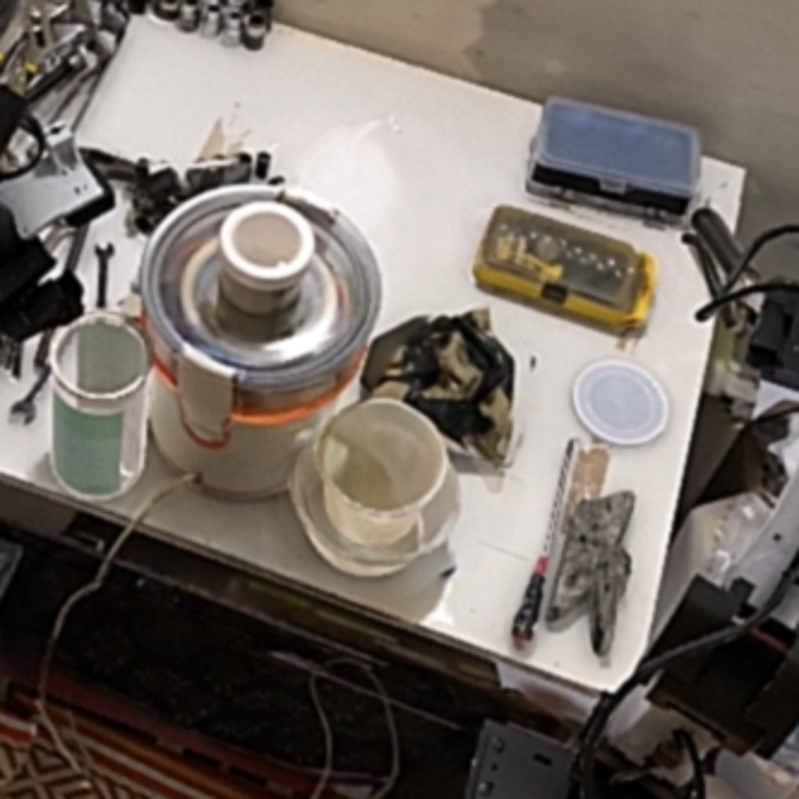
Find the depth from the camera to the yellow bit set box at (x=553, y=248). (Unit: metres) 1.71 meters.
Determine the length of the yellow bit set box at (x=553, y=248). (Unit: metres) 0.17 meters.
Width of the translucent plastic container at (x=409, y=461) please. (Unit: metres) 0.10 meters.
